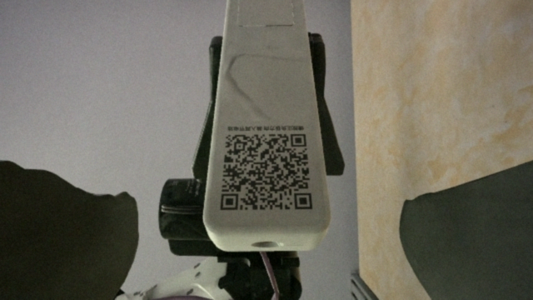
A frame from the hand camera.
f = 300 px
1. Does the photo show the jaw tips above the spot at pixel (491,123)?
no
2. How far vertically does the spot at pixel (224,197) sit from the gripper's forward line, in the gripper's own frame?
down: 0.9 cm
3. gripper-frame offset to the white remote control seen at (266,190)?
left: 0.1 cm, down: 0.7 cm, forward: 1.0 cm
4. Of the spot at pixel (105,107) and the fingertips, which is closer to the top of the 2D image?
the spot at pixel (105,107)
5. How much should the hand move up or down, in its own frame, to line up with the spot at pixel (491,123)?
down: 5.2 cm
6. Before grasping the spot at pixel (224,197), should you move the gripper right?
no
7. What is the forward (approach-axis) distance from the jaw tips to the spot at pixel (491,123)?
19.0 cm
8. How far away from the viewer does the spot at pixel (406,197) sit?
43.3 cm
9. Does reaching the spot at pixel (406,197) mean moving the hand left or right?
right
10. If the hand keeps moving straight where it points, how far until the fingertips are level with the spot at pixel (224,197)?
0.8 cm
